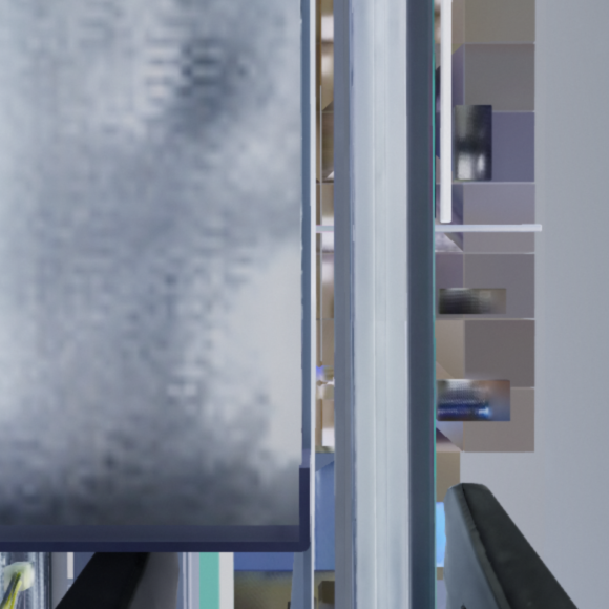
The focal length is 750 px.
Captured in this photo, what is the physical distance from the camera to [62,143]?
68 mm

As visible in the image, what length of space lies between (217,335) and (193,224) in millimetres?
10

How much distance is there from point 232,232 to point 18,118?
0.022 metres

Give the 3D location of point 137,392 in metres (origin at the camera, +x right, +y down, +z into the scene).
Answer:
(-0.016, 0.008, 0.070)

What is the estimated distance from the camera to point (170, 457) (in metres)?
0.070

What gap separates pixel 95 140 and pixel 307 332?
0.027m

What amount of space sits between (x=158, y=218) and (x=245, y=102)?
1.3cm

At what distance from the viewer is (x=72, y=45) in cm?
6.7

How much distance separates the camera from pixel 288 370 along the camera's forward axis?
69mm

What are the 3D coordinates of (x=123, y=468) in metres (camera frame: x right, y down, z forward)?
(-0.017, 0.015, 0.070)

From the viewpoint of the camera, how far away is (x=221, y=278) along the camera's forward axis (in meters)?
0.069

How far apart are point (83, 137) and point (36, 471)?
0.031 metres

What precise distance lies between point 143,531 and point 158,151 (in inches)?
1.42

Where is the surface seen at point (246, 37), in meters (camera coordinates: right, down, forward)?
(-0.005, -0.024, 0.067)

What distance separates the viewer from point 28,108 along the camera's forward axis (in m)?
0.068

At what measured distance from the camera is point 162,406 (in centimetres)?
7.0

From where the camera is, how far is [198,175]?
0.068 meters

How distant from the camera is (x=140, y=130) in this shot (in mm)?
68
